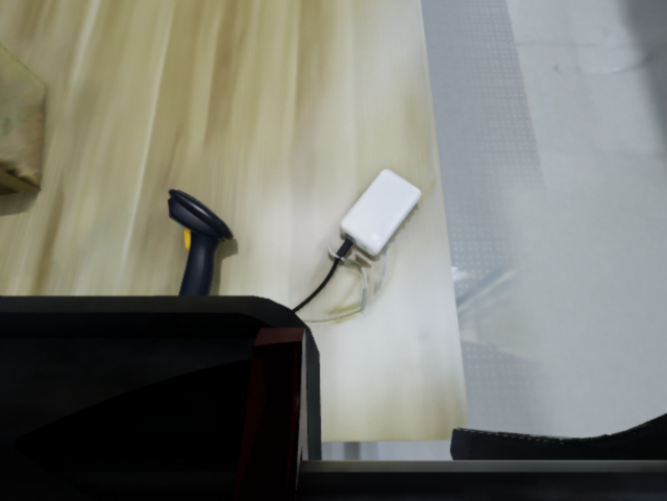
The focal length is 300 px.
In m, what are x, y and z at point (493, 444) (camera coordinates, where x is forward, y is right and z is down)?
(0.090, 0.048, 0.058)

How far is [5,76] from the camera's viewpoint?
1.370 feet

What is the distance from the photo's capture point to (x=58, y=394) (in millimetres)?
14

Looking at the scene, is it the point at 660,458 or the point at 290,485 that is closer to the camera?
the point at 290,485

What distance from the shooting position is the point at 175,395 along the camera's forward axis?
23mm

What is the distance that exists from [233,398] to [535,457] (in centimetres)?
8.5

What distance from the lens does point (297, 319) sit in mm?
21

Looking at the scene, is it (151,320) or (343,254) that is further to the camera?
(343,254)

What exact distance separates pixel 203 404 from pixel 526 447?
88 mm

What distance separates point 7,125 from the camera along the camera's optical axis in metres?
0.407

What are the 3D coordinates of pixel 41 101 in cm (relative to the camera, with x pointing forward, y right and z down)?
(47.0, -45.2, -23.0)

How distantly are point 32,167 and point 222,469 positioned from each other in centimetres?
60.8

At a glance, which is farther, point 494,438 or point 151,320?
point 494,438

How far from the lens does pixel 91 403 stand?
0.013 metres

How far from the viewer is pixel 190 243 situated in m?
0.383

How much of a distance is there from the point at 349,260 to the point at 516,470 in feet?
1.283

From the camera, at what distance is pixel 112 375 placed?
0.015m
